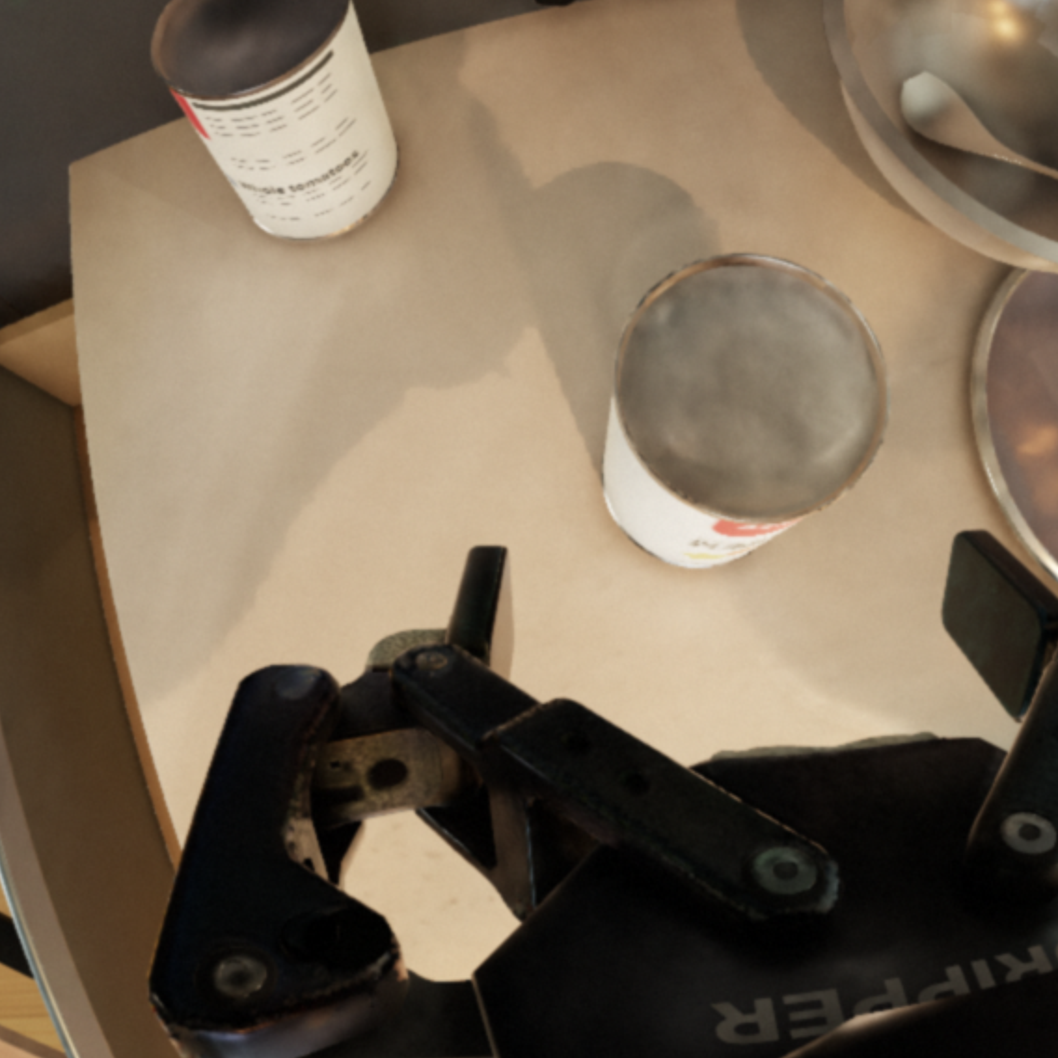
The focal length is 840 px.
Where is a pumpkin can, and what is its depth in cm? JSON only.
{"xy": [779, 358], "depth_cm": 22.4}
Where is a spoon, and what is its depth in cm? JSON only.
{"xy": [928, 94], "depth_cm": 37.4}
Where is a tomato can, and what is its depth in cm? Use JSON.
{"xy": [289, 88], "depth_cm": 25.2}
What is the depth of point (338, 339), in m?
0.33
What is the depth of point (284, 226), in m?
0.33
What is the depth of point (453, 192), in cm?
35.4
